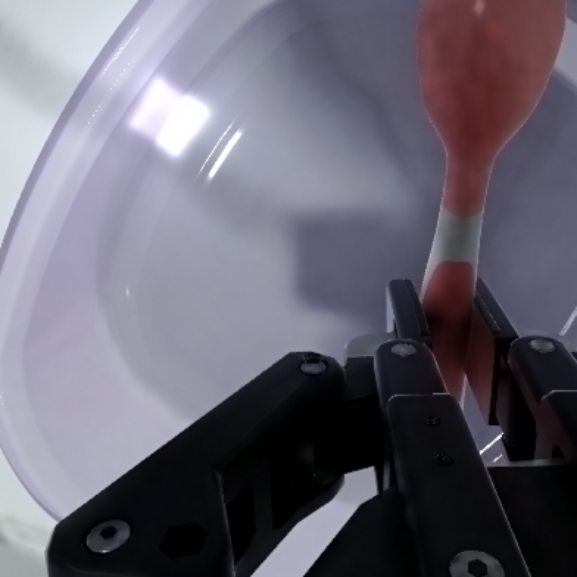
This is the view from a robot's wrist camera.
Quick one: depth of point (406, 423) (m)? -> ~0.094 metres
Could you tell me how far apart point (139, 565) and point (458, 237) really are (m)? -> ~0.084 metres
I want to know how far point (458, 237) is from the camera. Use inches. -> ~5.0 inches
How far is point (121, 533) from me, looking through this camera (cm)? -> ~8.4 centimetres
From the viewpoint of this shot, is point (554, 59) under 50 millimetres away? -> no
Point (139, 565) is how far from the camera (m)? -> ~0.079 metres
